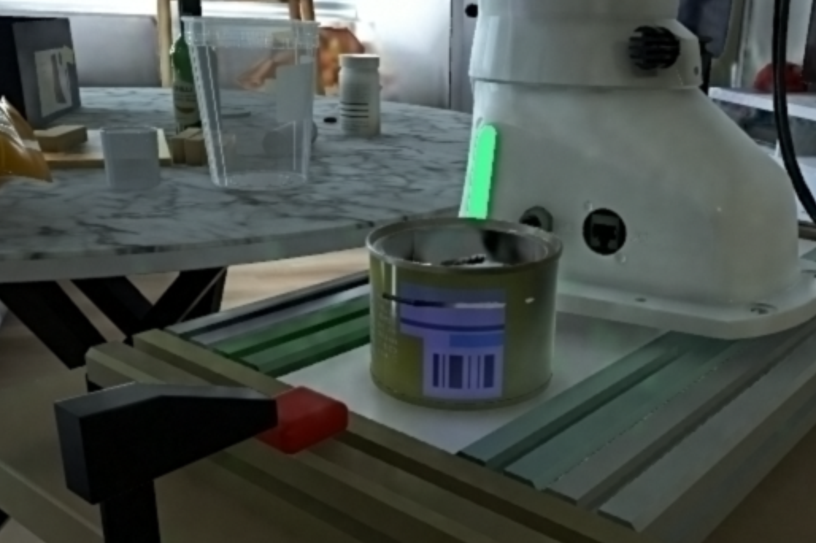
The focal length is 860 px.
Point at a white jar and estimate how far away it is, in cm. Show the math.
Location: (356, 124)
Edge pixels: (359, 68), (361, 138)
Apparent span = √((361 − 359)² + (138 − 68)²) = 70 px
True span ≈ 8.1 cm
Depth = focal length × true span / apparent span = 860 × 8.1 / 70 = 99.5 cm
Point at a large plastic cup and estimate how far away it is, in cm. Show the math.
Location: (240, 102)
Edge pixels: (244, 190), (250, 17)
Apparent span = √((250 − 244)² + (190 − 17)²) = 173 px
True span ≈ 14.1 cm
Depth = focal length × true span / apparent span = 860 × 14.1 / 173 = 70.1 cm
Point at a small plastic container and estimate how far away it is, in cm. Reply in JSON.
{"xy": [127, 154], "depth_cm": 71.1}
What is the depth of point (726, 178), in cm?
41.4
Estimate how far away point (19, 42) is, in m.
0.947
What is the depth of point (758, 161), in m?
0.441
